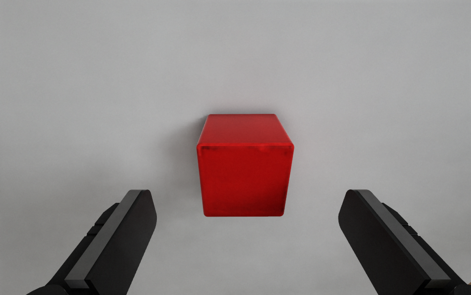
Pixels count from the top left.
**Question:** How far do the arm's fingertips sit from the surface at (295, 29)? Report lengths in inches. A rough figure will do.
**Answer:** 4 inches

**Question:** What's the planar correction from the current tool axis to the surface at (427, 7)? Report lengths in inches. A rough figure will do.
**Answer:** right: 4 inches and up: 3 inches

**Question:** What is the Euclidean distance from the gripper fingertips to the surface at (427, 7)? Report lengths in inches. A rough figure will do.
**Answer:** 5 inches

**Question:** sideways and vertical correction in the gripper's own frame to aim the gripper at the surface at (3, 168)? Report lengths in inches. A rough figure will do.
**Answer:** left: 7 inches and down: 1 inch

